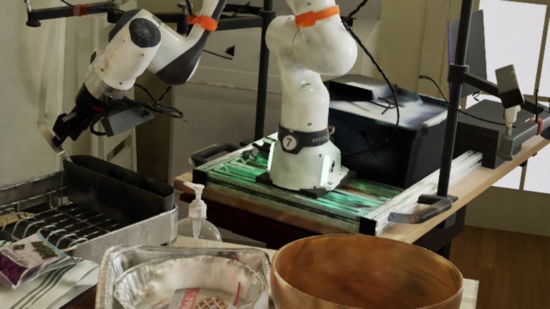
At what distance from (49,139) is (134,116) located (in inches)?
8.78

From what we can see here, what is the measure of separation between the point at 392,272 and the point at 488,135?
1300 millimetres

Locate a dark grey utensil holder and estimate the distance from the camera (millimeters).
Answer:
(99, 179), 2348 millimeters

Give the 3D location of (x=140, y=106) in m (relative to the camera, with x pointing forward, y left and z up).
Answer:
(2.304, 0.275, 0.097)

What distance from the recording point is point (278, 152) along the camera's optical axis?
267.2 centimetres

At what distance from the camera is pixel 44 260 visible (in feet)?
5.844

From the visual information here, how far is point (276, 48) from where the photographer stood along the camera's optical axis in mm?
2617

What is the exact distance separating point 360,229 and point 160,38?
0.664m

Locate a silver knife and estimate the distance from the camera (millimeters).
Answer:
[59, 150], 2410 millimeters

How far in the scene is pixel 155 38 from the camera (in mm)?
2208

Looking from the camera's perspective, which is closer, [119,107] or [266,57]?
[119,107]

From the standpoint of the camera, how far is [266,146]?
2.927m

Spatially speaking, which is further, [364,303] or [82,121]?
[82,121]

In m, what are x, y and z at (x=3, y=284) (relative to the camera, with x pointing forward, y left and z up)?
(1.783, 0.428, -0.205)

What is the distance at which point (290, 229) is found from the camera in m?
2.658

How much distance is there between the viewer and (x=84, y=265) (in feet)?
6.092

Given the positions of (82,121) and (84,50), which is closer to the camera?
(82,121)

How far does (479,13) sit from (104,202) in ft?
4.068

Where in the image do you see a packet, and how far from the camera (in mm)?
(19, 260), 1769 mm

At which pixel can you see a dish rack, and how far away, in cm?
[37, 195], 238.3 cm

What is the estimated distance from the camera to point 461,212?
3050 mm
